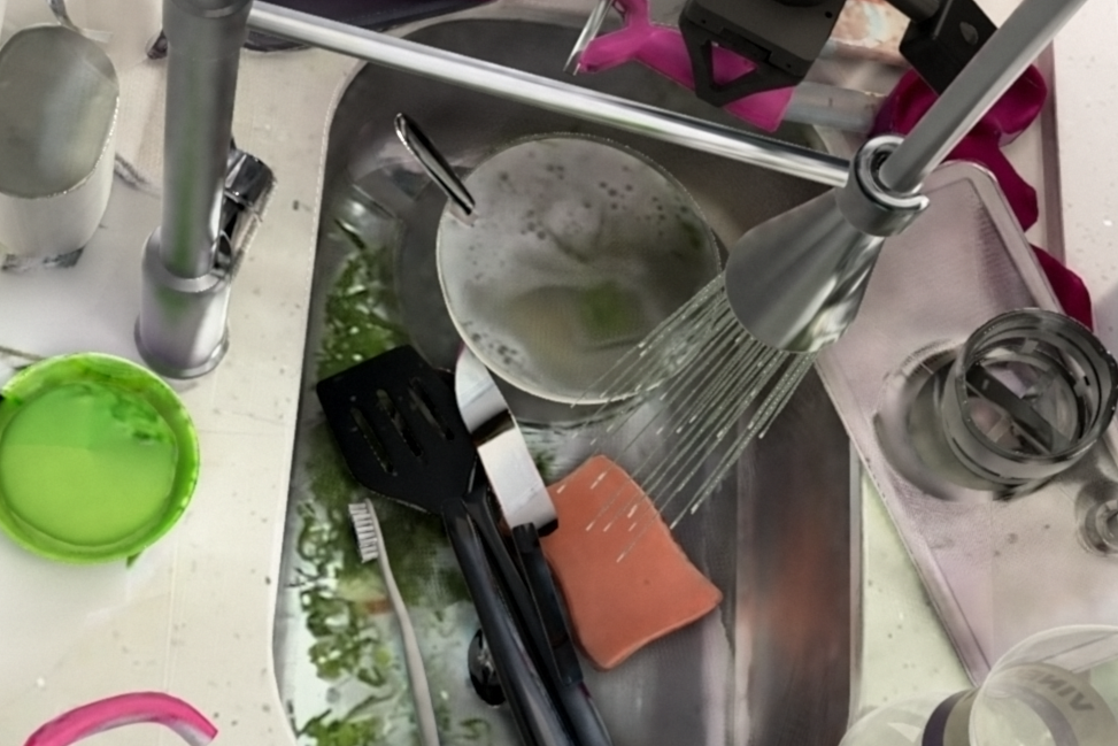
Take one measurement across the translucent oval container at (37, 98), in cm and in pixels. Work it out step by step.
Actual size ≈ 11.5 cm
Edges: (31, 256), (52, 23)
Size in pixels = √((52 − 31)² + (256 − 23)²) = 234 px
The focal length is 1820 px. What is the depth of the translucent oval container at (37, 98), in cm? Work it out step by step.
Depth = focal length × actual size / size in pixels = 1820 × 11.5 / 234 = 89.4 cm
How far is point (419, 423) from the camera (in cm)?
108.2
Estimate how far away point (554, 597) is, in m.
1.05
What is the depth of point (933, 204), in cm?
96.8
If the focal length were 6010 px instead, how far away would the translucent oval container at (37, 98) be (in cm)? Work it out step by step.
Depth = focal length × actual size / size in pixels = 6010 × 11.5 / 234 = 295.4 cm
